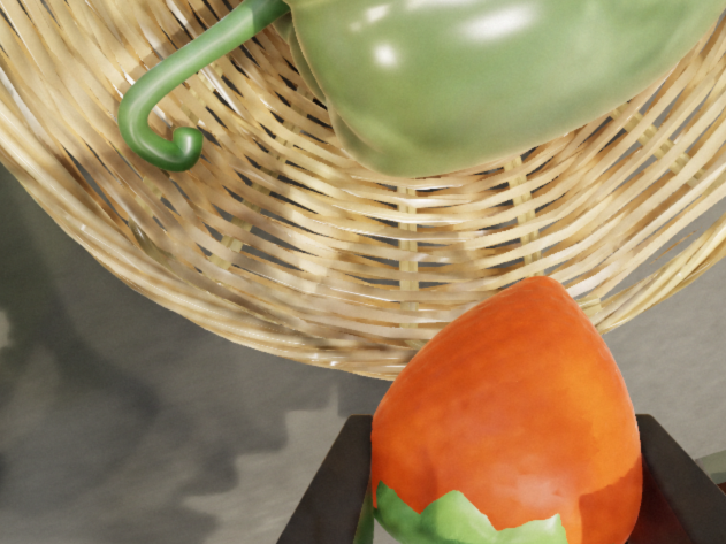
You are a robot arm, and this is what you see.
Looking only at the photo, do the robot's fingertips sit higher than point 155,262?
no
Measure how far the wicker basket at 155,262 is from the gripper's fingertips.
6.9 cm
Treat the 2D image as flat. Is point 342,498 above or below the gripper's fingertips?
below
